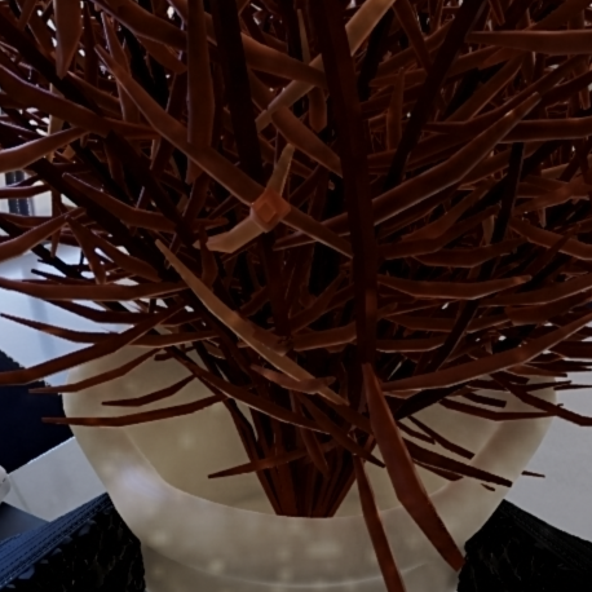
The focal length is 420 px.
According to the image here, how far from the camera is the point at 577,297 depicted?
0.028 meters

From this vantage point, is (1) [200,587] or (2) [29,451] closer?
(1) [200,587]

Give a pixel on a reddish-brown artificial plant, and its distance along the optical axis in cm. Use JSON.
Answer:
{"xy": [331, 257], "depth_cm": 5.7}

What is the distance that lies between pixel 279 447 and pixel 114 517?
37 mm

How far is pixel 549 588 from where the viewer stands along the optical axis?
4.5 centimetres

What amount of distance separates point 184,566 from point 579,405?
0.469 meters

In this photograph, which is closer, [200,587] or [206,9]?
[206,9]

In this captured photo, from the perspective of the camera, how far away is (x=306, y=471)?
3.31 inches

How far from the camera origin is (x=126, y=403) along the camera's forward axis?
62mm

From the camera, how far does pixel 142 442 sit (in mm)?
82

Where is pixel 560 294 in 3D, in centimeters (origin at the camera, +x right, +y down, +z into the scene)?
(3.1, 0.0, 4.2)

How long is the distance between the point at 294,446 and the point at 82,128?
69 mm

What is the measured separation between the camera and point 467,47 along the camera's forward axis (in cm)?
4.2

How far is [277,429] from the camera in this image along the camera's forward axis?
7.3 centimetres

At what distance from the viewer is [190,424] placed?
10.1cm

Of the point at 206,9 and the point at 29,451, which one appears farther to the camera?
the point at 29,451

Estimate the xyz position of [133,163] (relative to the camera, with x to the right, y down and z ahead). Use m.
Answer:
(-0.015, -0.013, 0.036)

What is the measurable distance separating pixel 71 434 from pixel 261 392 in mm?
451
